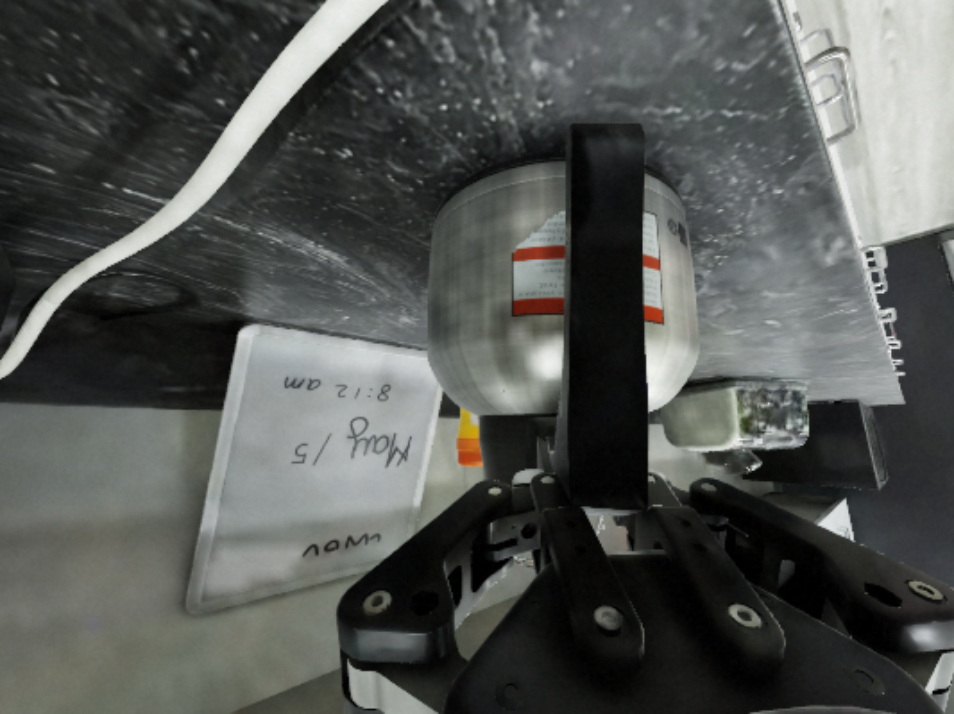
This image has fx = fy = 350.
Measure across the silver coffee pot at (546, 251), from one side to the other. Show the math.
True size ~ 13.7 cm
Opposite edges: (427, 318), (698, 318)
Apparent size = 698 - 427 = 271 px
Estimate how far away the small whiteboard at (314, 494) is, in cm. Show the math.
True size ~ 35.0 cm
Opposite edges: (296, 588), (345, 338)
Apparent size = sqrt((345 - 296)**2 + (588 - 338)**2) = 255 px
Depth = focal length * true size / apparent size = 350 * 35.0 / 255 = 48.0 cm
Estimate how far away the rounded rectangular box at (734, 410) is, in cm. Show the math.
True size ~ 17.2 cm
Opposite edges: (734, 377), (734, 450)
Apparent size = 450 - 377 = 73 px
Depth = focal length * true size / apparent size = 350 * 17.2 / 73 = 82.5 cm
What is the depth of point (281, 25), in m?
0.120
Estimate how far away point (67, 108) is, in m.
0.149
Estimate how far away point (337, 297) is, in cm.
35.3
